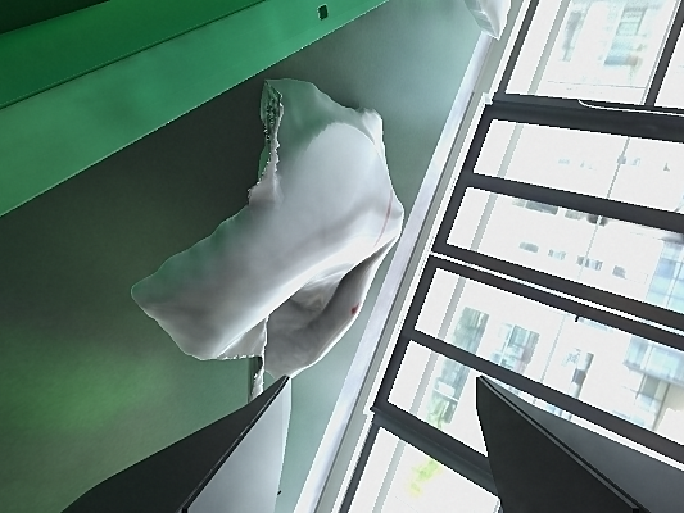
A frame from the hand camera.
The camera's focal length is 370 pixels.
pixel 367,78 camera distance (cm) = 34.4
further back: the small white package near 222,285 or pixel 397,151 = pixel 397,151
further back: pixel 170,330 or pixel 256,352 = pixel 256,352
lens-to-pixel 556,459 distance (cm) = 7.7
